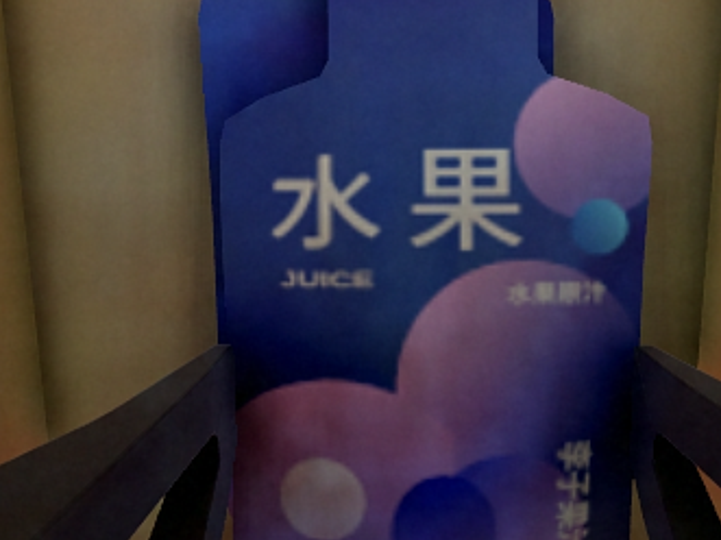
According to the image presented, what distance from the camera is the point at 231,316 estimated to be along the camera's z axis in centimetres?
11.9

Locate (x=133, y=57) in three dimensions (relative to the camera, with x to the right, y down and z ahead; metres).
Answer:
(-0.044, -0.042, 0.148)

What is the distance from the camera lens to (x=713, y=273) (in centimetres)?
15.0

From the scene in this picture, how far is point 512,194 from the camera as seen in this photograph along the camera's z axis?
11.2 centimetres

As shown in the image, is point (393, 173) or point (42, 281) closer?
point (393, 173)

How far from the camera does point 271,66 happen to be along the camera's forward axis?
138 millimetres

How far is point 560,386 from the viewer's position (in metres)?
0.114

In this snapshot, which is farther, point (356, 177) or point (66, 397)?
point (66, 397)

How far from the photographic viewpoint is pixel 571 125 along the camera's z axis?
0.111m

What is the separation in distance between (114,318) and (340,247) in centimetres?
6.7

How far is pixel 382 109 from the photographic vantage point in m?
0.114

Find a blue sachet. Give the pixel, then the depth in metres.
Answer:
(517,199), 0.112 metres

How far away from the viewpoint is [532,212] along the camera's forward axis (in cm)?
11.2

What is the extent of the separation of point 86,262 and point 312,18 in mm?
68

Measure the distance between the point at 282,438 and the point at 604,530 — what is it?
54mm

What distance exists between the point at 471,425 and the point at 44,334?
0.096m

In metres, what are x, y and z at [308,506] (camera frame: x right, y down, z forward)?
(-0.008, 0.037, 0.119)
